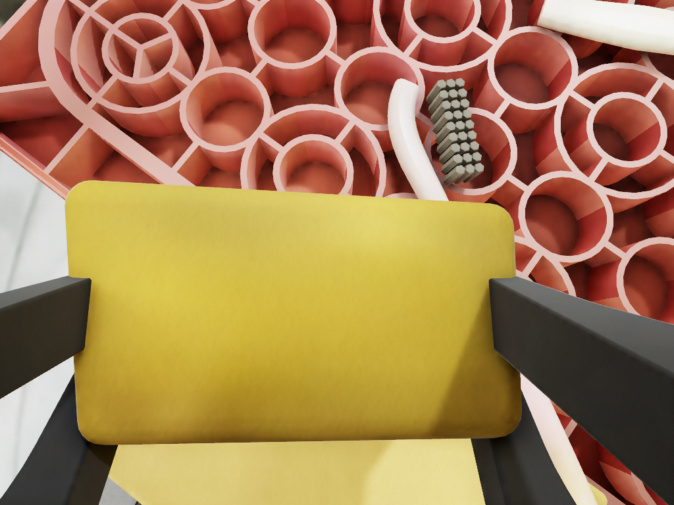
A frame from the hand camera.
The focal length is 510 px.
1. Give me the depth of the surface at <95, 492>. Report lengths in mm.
75mm.
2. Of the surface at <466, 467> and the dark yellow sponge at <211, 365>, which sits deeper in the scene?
The surface at <466, 467>.
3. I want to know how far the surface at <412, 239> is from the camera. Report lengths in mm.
73mm.
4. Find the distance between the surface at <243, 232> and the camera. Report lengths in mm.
73mm.
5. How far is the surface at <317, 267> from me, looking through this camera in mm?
72mm.
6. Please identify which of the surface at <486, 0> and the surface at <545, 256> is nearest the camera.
The surface at <545, 256>.
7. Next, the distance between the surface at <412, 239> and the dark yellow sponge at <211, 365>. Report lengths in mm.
33mm.
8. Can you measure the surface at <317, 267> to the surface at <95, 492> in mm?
47mm.
